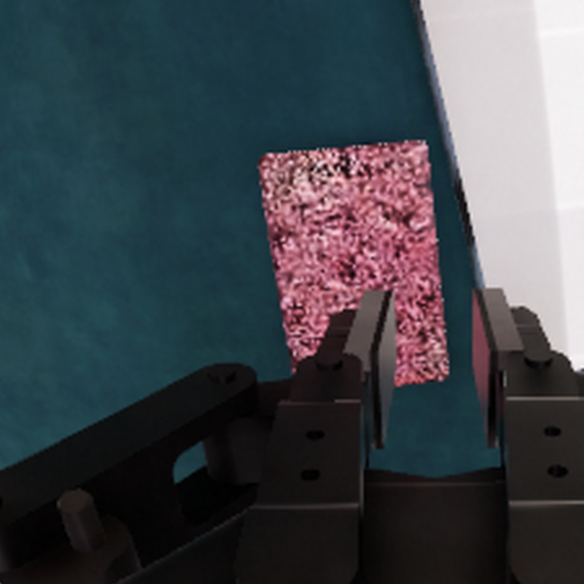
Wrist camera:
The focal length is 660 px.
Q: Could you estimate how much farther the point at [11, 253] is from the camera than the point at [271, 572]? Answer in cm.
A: 19.6
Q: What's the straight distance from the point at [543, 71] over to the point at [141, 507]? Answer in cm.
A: 16.8
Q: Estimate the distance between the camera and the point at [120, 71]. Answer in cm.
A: 21.9
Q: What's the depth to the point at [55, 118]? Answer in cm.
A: 23.1
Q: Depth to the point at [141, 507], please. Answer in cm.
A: 9.7
